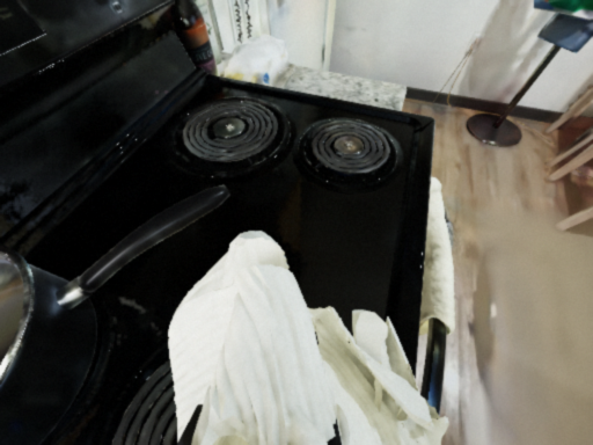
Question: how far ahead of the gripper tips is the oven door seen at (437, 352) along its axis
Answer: Approximately 8.6 in.

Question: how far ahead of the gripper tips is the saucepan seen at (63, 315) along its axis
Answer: Approximately 4.9 in.

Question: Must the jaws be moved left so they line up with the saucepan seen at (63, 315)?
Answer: yes

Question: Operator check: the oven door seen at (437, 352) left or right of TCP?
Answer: Right for the oven door seen at (437, 352).

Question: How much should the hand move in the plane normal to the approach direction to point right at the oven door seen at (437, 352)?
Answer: Go 8.0 in to the right and 4.1 in down.

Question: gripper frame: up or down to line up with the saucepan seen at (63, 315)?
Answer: Move down.

